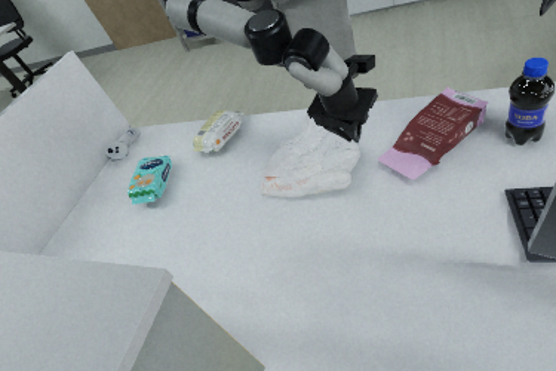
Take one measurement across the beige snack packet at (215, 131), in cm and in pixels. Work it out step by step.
Real size ≈ 14.2 cm
Endpoints: (198, 151), (234, 111)
Size in pixels = √((234 − 198)² + (151 − 111)²) = 54 px
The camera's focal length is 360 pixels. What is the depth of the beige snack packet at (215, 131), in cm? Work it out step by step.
Distance from the camera = focal length × real size ÷ size in pixels = 360 × 14.2 ÷ 54 = 94.7 cm
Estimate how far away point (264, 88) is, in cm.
255.1
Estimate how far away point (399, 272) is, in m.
0.568
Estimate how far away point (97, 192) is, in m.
1.002
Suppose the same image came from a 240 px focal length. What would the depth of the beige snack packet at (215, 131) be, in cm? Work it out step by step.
Distance from the camera = focal length × real size ÷ size in pixels = 240 × 14.2 ÷ 54 = 63.1 cm
